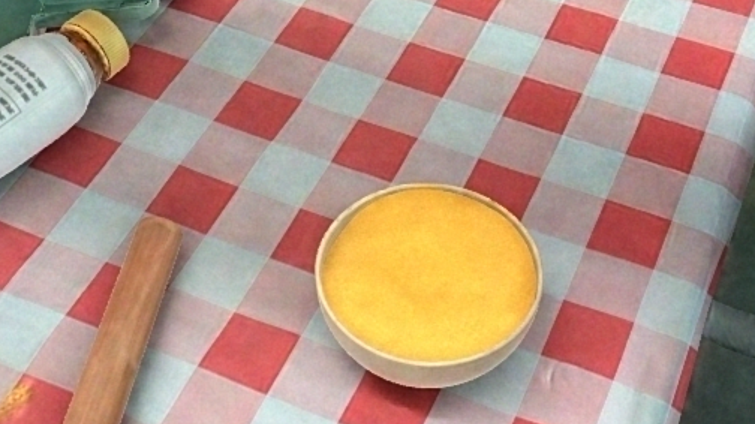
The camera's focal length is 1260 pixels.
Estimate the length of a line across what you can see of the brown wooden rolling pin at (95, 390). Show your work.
Physical size ≈ 2.5 cm
Endpoints: (77, 384), (127, 402)
Apparent size = √((127 - 77)² + (402 - 384)²) = 53 px
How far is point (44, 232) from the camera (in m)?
0.712
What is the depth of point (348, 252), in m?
0.654
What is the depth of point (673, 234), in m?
0.730
